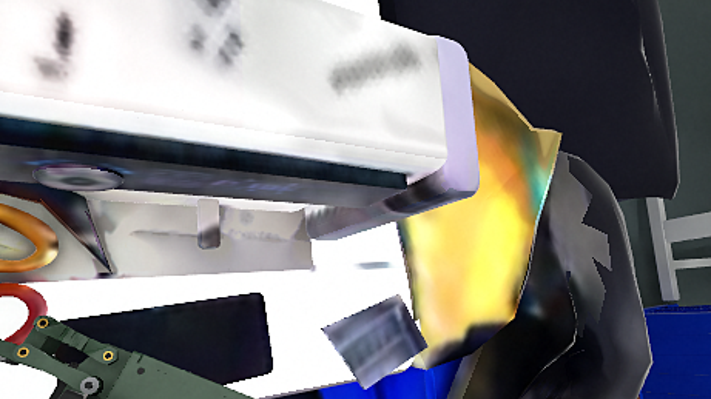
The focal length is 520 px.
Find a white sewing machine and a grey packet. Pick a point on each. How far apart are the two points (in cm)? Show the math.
White sewing machine: at (128, 57), depth ≈ 24.0 cm
Grey packet: at (390, 344), depth ≈ 57.1 cm
Offset across the image ≈ 23.0 cm
Depth offset = 57.1 − 24.0 = 33.1 cm
Distance = √(offset across the image² + depth offset²) = √(23.0² + 33.1²) = 40.3 cm
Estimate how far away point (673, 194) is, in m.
1.699
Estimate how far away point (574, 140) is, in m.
1.302
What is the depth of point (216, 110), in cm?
26.2
